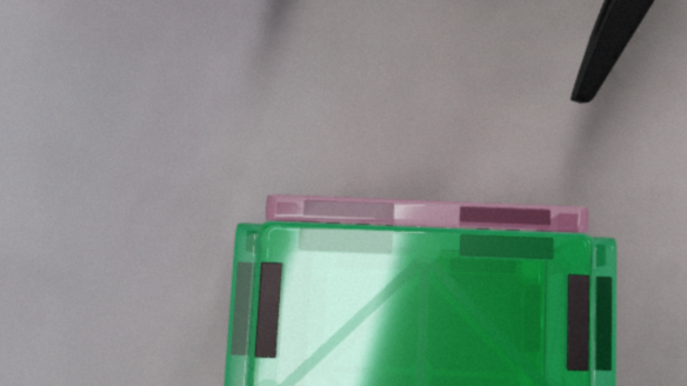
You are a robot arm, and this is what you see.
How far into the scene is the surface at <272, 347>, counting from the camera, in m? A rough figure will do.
0.19 meters
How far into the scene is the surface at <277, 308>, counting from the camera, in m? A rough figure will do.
0.19 meters
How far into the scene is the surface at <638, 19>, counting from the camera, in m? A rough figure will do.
0.17 meters
